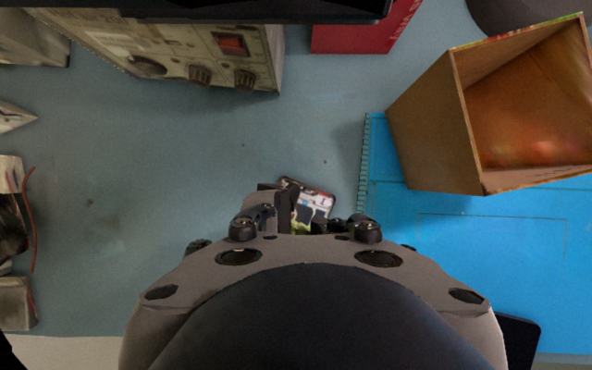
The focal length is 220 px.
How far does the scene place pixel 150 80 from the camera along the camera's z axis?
0.29 m

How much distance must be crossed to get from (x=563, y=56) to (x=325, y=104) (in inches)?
8.23

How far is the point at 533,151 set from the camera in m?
0.21

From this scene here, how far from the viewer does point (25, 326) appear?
0.957 feet

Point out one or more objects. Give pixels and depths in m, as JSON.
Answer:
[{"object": "tall brown box", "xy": [479, 147], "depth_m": 0.275}]

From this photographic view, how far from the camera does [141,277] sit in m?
0.30

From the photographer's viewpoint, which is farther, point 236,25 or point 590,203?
point 590,203

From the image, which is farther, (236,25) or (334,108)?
(334,108)

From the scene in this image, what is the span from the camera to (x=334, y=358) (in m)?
0.02

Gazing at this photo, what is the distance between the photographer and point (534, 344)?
28.4cm

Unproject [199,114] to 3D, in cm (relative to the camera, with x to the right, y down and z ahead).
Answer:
(-12.8, -9.4, 29.3)

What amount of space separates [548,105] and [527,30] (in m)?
0.07

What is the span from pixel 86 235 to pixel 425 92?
0.44 m

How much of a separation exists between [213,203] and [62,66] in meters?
0.26

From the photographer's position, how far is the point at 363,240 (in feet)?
0.24

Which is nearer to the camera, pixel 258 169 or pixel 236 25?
pixel 236 25

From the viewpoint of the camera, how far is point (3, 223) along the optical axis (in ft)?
0.87

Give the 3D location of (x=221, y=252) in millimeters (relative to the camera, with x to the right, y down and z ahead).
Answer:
(-22, 20, 64)
